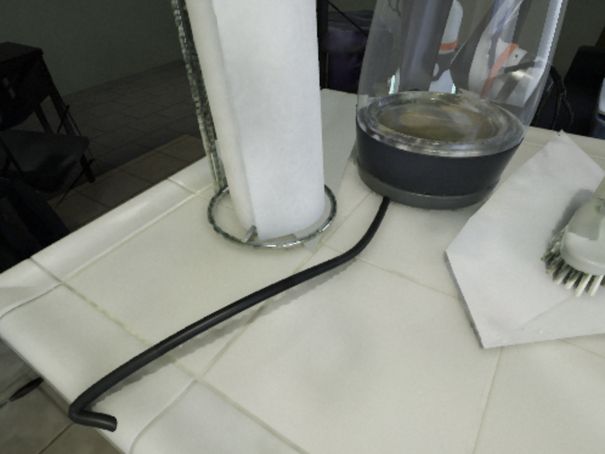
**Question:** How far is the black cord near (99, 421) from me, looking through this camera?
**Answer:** Maybe 0.191 m.

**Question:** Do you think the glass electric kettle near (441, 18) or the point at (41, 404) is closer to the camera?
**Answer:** The glass electric kettle near (441, 18) is the nearer one.

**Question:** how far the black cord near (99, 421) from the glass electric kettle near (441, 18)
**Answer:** It's about 0.339 m.

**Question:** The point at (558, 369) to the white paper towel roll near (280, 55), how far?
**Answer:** Just about 0.264 m.

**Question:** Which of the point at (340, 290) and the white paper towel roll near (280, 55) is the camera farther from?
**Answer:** The farther one is the point at (340, 290).

